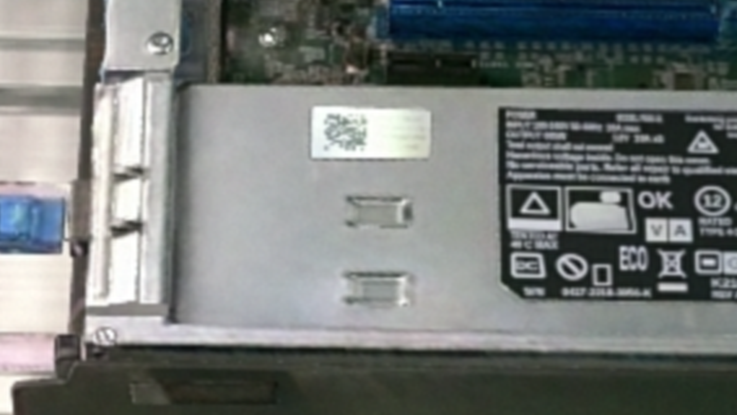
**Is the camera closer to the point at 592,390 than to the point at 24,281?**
yes

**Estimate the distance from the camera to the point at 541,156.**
86.4 centimeters

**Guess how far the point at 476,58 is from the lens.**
104.6 centimeters

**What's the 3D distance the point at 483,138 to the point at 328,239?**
4.3 centimeters

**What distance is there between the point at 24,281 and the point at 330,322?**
22.1 centimeters

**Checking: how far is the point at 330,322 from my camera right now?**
84.0 centimeters

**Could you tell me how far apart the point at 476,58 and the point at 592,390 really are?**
22.3 centimeters

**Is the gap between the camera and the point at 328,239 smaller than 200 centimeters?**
yes

